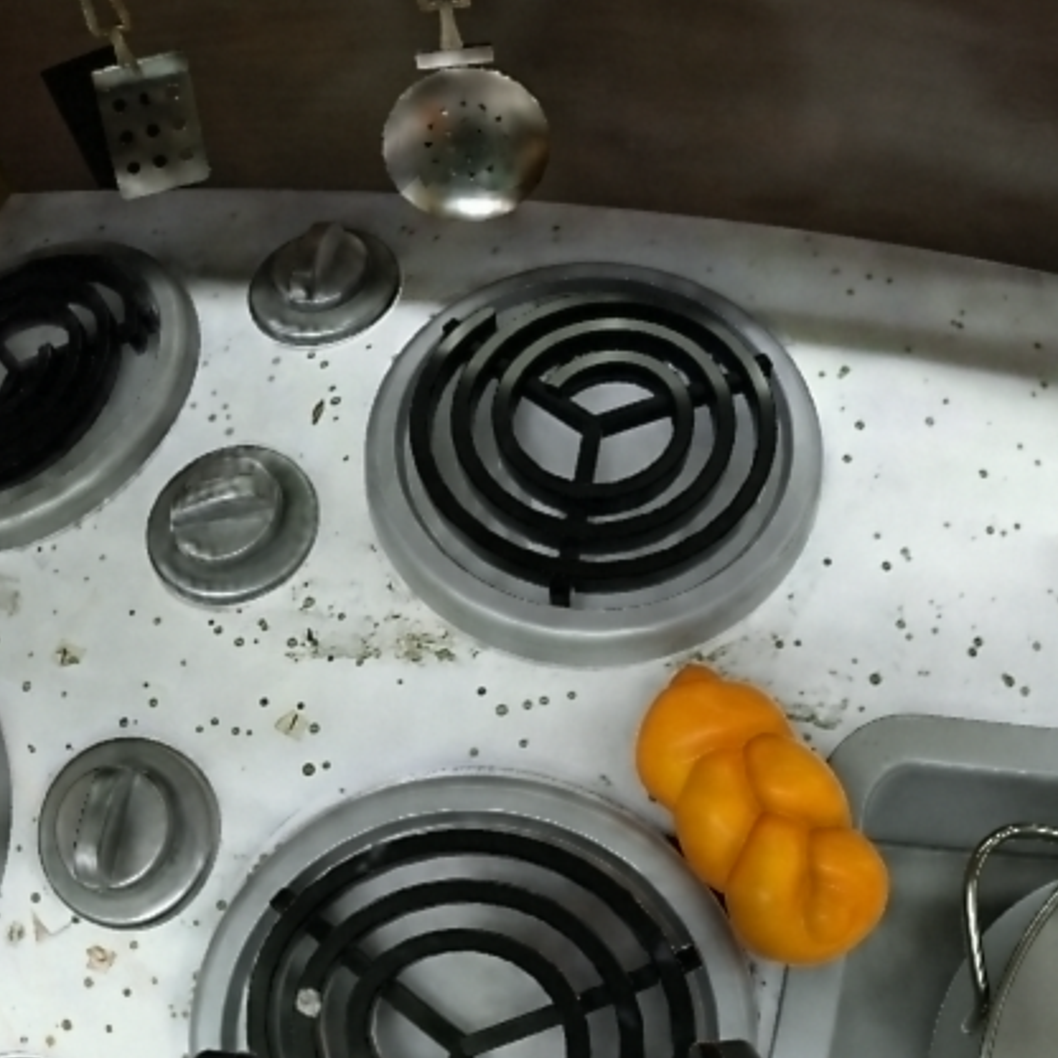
the hob knob @ (209, 522) real width (millimetres): 32
d(the orange toy food @ (738, 802), the hanging utensil @ (415, 113)) (millimetres): 187
measured depth of the hob knob @ (209, 522) (millimetres): 256
Distance (the hanging spatula @ (148, 179), the hob knob @ (209, 522)) (millimetres): 105
farther object (the hanging spatula | the orange toy food): hanging spatula
